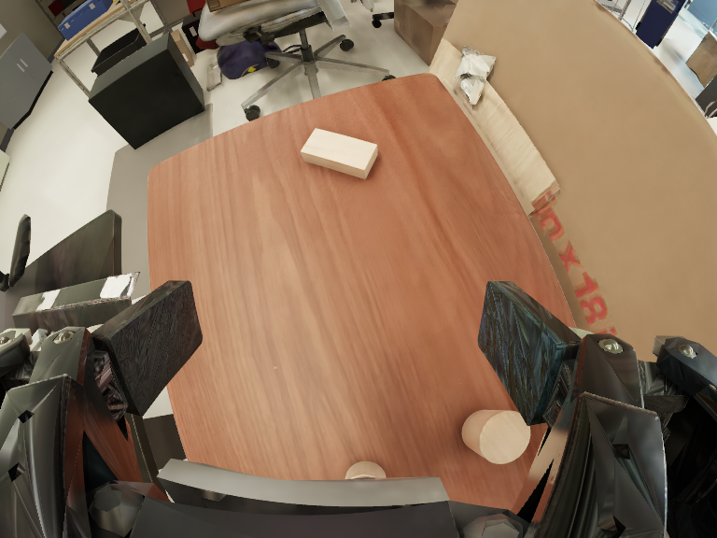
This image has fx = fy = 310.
| the grey chair located at (267, 23) observed depth (cm) | 73.3 |
| depth reading for the wooden block located at (330, 148) (cm) | 25.1 |
| the black box located at (129, 92) z distance from camera (cm) | 98.1 |
| spatial distance the black box located at (129, 92) to the crumpled silver tape located at (481, 68) (cm) | 148.5 |
